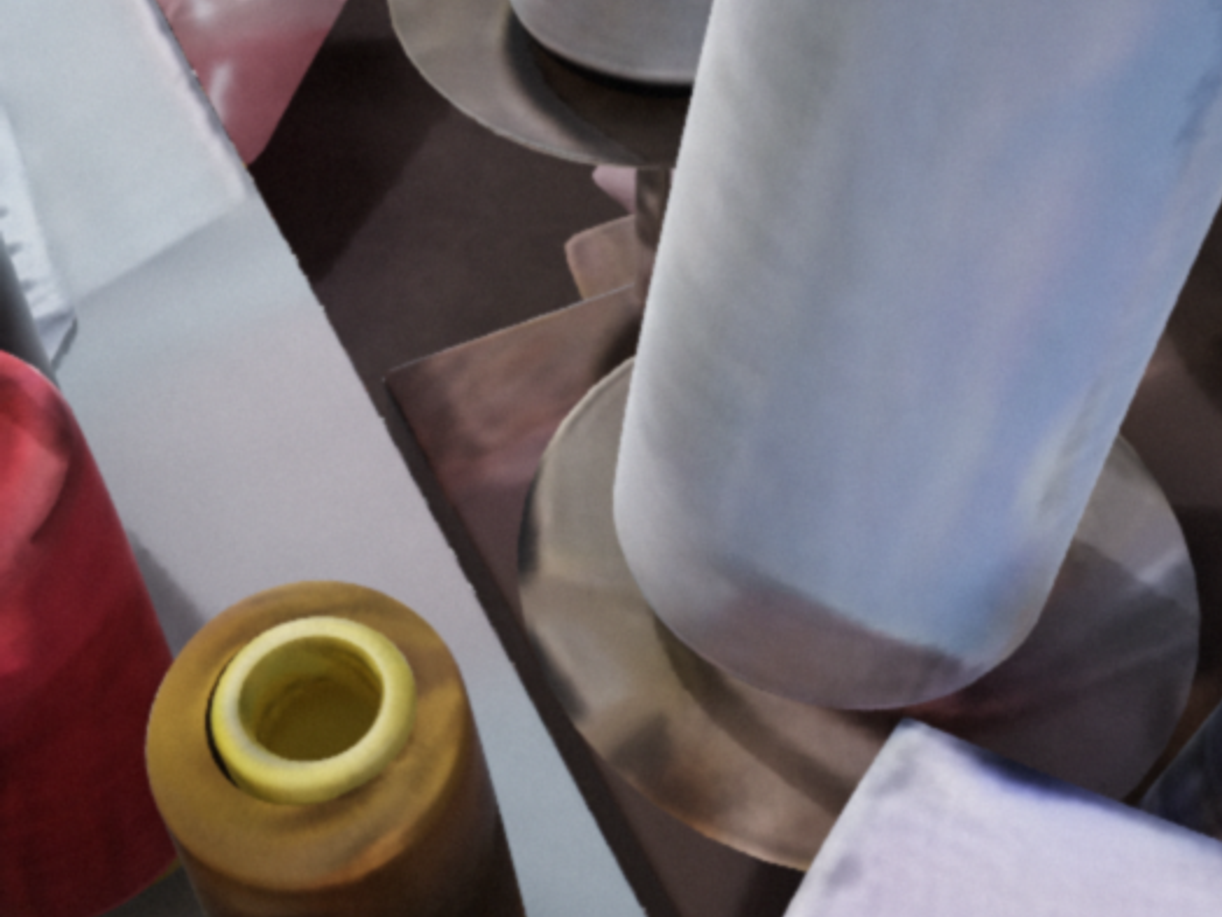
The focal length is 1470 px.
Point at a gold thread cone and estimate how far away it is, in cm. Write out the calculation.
Position in the image: (308, 766)
Opposite edges: (196, 894), (489, 769)
Size in pixels = sqrt((489 - 196)**2 + (894 - 769)**2) = 319 px
Real size ~ 3.9 cm
Distance from the camera = focal length * real size / size in pixels = 1470 * 3.9 / 319 = 18.0 cm
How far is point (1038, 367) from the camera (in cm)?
15.4
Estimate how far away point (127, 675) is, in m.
0.222
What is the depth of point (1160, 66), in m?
0.128
